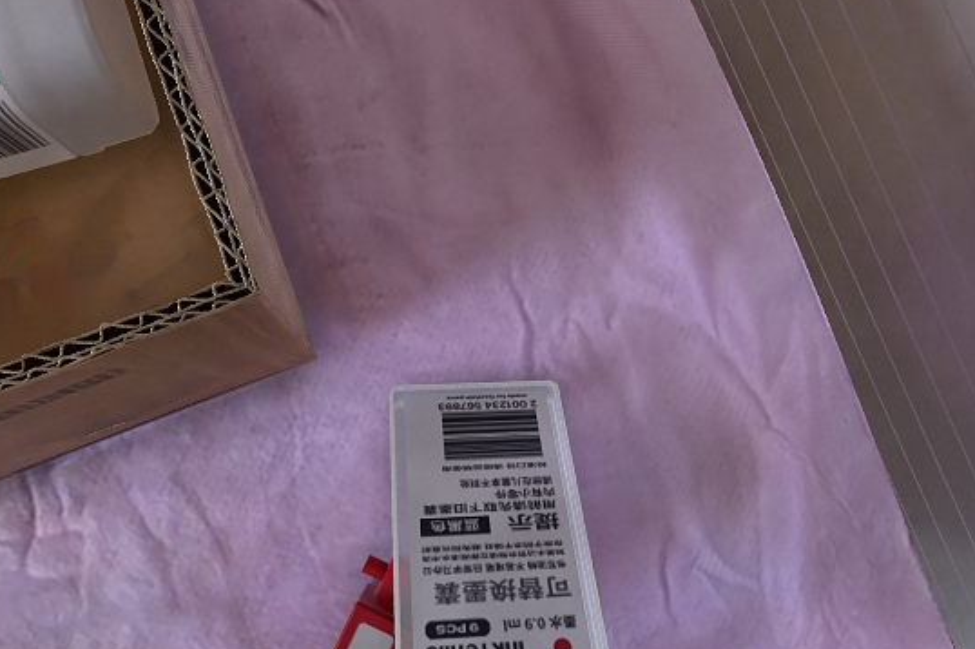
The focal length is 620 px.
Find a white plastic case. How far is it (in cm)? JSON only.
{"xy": [495, 629], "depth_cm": 15.0}
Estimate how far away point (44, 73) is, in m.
0.137
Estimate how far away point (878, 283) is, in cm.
40.8
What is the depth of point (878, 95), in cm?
35.5
